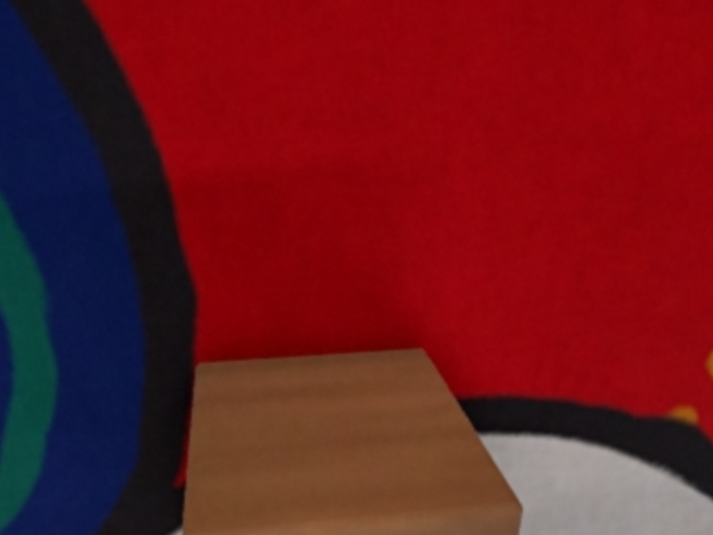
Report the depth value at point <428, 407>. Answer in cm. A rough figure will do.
11 cm
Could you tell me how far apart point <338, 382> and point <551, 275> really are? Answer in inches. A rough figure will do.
2 in
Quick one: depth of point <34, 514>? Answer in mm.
131 mm
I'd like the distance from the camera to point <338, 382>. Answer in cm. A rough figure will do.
12 cm
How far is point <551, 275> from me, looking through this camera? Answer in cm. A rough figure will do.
14 cm
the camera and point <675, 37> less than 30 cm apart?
Yes
